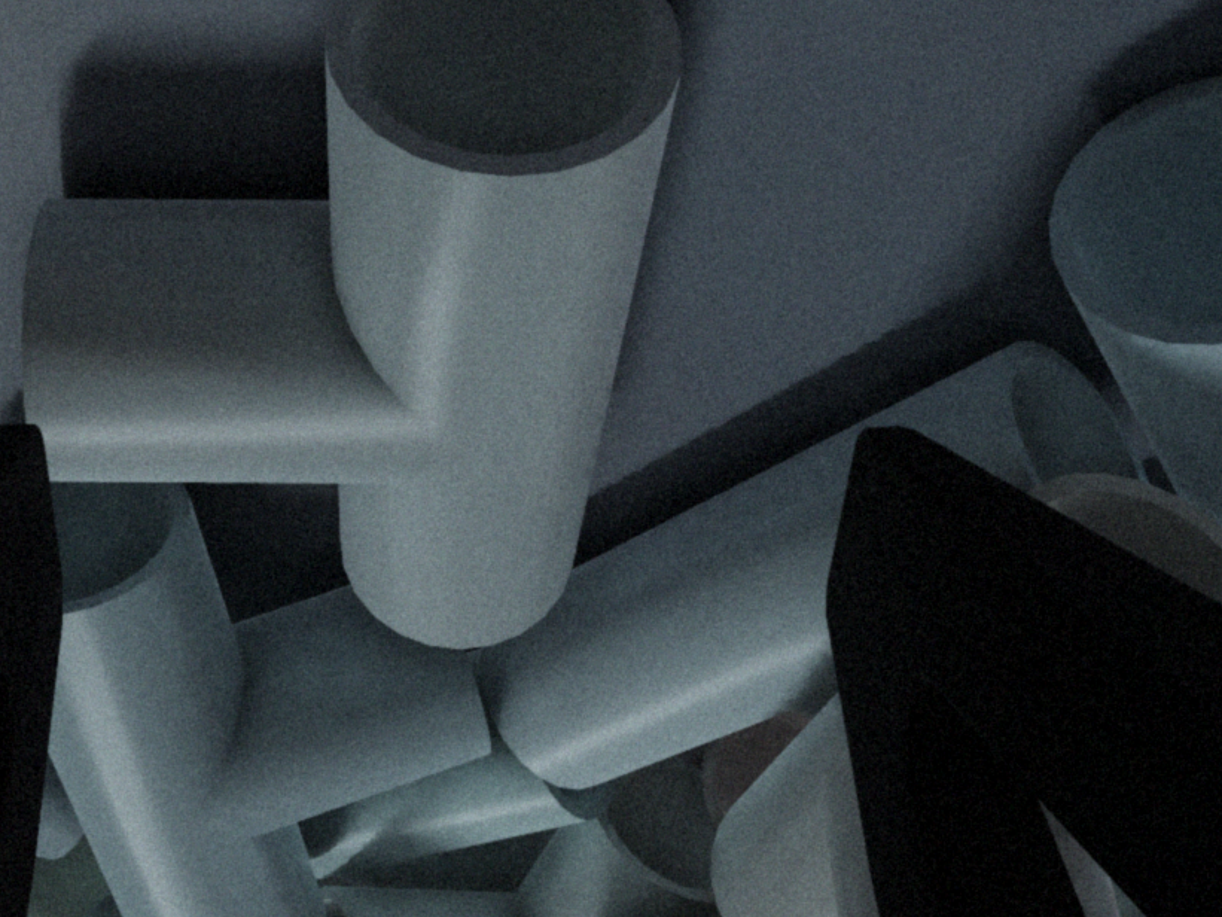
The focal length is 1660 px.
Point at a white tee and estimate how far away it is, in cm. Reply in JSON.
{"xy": [398, 341], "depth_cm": 12.4}
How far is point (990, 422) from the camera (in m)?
0.150
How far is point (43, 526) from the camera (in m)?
0.096
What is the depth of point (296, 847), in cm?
20.2
